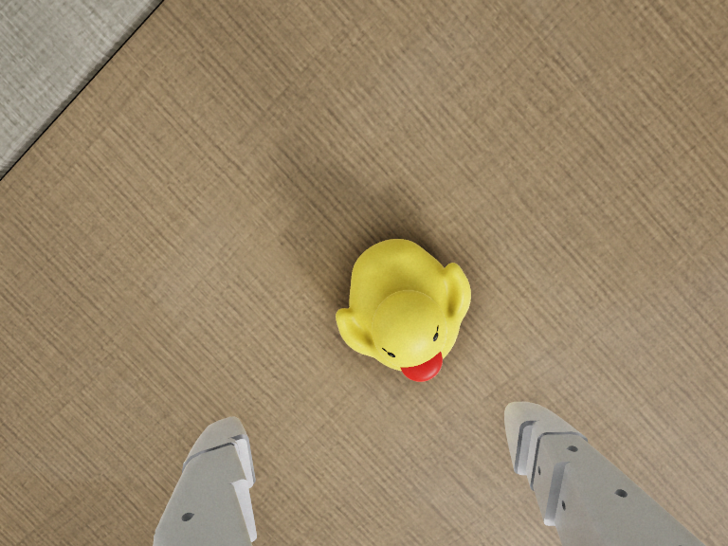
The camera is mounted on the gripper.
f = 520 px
The yellow duck at (411, 337) and point (276, 125) are 2.6 in apart.
Point (99, 306) and point (75, 501) are 2.4 in apart.
Point (717, 528) and point (590, 285) are 3.1 in apart.
Point (703, 283) and point (209, 127) are 5.3 in apart.
The z-distance from the camera to point (99, 306) is 5.8 in.
Point (717, 528) and the yellow duck at (411, 337) differ in depth, and the closer of them is the yellow duck at (411, 337).
The distance between the camera and point (703, 283) comes out to 5.3 in.
